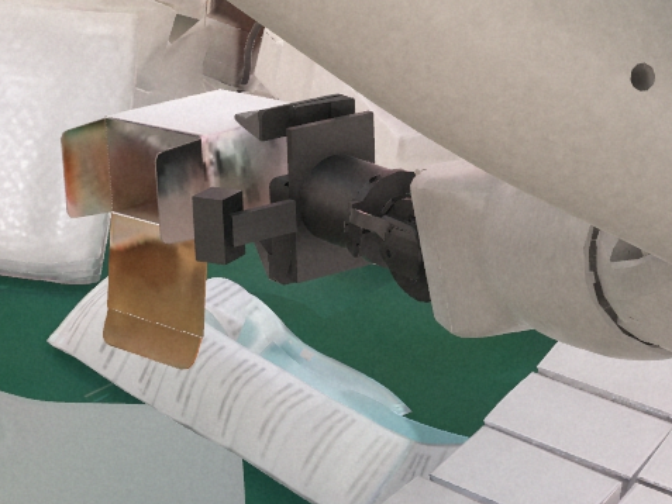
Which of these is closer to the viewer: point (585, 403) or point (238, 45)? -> That would be point (585, 403).
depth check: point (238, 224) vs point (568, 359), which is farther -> Point (568, 359).
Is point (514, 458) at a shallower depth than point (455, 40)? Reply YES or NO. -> NO
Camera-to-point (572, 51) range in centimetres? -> Maybe 92 cm.
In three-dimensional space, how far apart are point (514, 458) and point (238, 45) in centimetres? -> Just about 69 cm.
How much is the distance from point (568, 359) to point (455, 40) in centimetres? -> My estimate is 86 cm.
